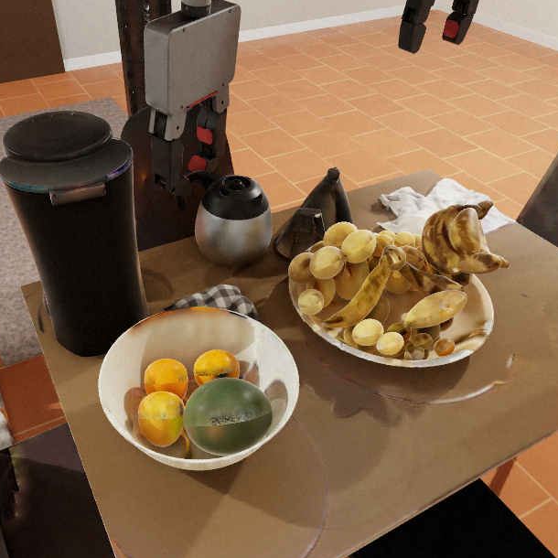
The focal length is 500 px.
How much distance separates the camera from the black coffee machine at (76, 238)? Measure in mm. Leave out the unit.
593
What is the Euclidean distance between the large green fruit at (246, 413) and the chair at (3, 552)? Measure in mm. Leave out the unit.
471
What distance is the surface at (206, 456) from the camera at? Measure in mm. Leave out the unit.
610
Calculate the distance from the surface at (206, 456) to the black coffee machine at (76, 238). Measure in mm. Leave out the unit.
320
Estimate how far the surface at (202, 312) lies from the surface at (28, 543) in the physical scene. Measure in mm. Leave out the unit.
498
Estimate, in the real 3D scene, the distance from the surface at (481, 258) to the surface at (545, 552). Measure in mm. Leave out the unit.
515
